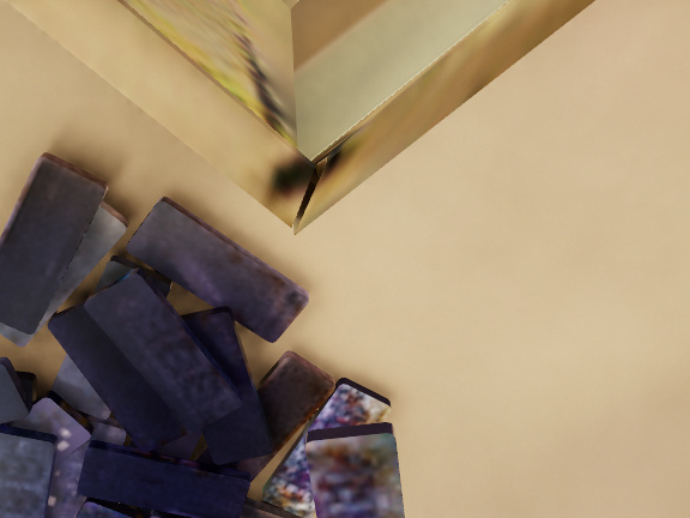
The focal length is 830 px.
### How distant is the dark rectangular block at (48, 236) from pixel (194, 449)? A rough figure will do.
5 cm.

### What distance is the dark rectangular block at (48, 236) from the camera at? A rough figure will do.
12 cm.

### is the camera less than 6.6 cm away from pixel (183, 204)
No.

